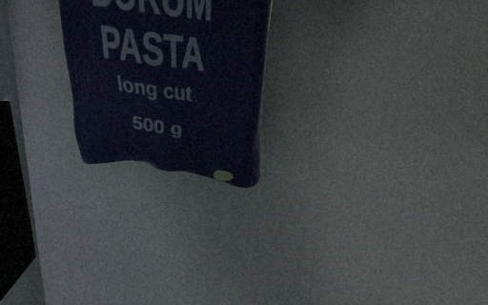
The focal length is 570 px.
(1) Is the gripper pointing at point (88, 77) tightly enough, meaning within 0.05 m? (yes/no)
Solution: no
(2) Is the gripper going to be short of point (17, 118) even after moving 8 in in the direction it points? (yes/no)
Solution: no
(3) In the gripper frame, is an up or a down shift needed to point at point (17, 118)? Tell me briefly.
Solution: Shift down.
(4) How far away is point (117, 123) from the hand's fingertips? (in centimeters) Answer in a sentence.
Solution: The Euclidean distance from the gripper fingertips to point (117, 123) is 13 cm.
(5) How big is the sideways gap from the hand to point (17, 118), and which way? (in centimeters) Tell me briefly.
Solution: Measured left/right from the fingertips, point (17, 118) sits 12 cm left.
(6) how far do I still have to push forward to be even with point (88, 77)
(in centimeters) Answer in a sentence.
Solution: The approach depth from the fingertips to point (88, 77) is about 10 cm.
